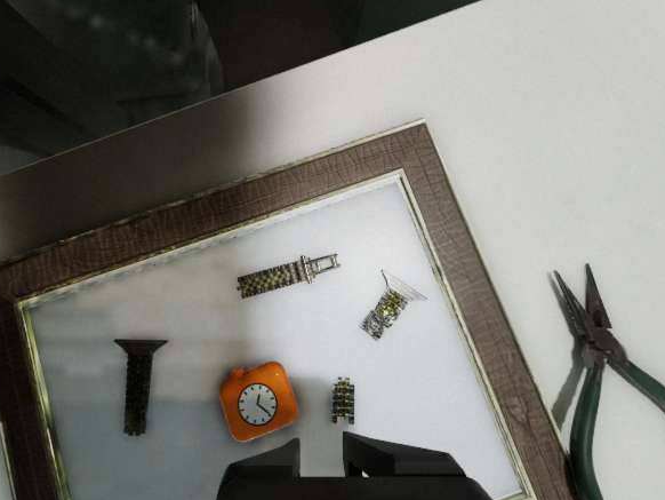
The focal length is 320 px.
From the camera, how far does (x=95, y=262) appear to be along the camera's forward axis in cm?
18.5

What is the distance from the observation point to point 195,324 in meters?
0.194

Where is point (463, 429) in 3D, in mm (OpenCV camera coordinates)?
(73, 103, 207)

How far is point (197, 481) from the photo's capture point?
18.9 centimetres

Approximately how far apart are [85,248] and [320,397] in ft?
0.564

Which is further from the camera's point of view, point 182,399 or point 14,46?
point 14,46

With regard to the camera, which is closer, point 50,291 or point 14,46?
point 50,291

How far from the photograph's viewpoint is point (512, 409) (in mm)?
206

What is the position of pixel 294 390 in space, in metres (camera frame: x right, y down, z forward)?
(-0.025, 0.083, 0.198)

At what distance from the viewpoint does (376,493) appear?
0.089 metres

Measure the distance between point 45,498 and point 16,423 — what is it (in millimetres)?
45

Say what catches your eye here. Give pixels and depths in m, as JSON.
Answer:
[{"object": "watch band", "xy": [390, 309], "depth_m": 0.205}, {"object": "orange watch", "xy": [248, 394], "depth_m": 0.184}]

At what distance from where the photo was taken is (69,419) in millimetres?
183

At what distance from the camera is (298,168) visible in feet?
0.664

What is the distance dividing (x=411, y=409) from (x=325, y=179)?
14.7 centimetres

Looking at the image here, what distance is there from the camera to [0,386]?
0.175 m

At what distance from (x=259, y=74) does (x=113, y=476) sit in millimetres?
1040
